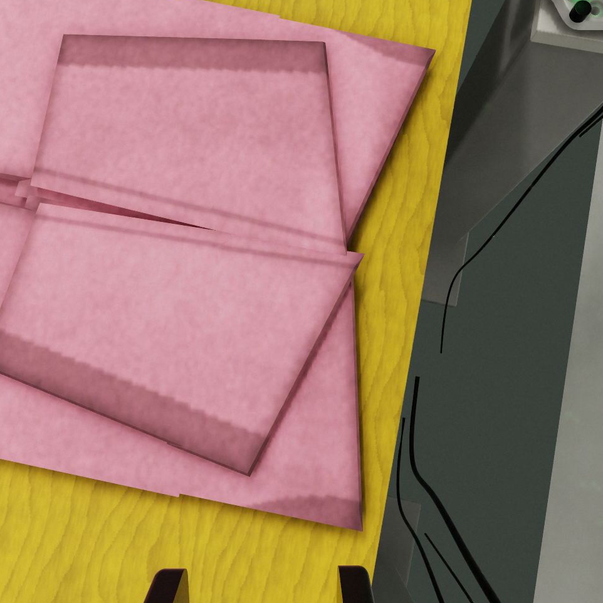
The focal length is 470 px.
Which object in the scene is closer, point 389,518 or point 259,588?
point 259,588

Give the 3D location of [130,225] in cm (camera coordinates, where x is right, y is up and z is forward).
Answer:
(-6.0, 2.6, 16.5)

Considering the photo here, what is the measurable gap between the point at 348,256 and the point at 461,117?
0.626 meters

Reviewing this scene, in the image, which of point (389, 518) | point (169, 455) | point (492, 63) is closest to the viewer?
point (169, 455)

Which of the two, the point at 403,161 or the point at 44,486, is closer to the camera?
the point at 44,486

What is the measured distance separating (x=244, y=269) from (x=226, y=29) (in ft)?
0.315

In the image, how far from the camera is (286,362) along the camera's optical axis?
15.6cm

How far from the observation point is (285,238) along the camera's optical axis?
0.165 metres

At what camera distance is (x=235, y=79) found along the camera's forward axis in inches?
6.89

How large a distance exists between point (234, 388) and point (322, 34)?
0.139 m

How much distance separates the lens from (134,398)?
153mm

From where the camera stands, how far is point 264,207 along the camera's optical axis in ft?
0.546

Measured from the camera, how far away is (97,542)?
157mm

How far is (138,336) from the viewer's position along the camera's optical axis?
0.515ft

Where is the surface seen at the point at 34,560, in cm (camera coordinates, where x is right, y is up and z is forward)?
(-9.1, -8.9, 15.5)

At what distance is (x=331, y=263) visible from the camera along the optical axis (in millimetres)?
163

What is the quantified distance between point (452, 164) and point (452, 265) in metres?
0.352

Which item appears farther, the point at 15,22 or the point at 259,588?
the point at 15,22

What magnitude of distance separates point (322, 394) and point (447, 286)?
935 millimetres

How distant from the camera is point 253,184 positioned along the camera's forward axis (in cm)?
16.8

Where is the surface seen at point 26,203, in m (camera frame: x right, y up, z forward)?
(-0.100, 0.036, 0.171)

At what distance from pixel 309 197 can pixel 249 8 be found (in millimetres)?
91

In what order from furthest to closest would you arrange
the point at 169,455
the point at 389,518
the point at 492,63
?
the point at 389,518 > the point at 492,63 > the point at 169,455
